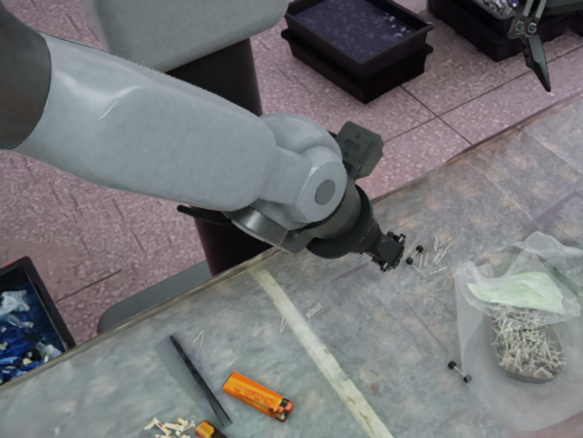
How far does the camera sit from point column 342, row 60 (cm)? Digits only.
224.0
How far does the camera sit from the crate near column 442, row 13 (cm)? Digits only.
251.9
How far does the camera sit from point column 346, row 92 (cm)? Digits only.
233.4
How far does the camera sit from point column 192, row 121 (cm)? Digits only.
43.8
How far does the camera sit from the clear bag near column 505, row 371 (cm)? Digits only.
72.1
How far does the camera sit from the black tweezers near column 180, row 350 (cm)? Digits only.
84.3
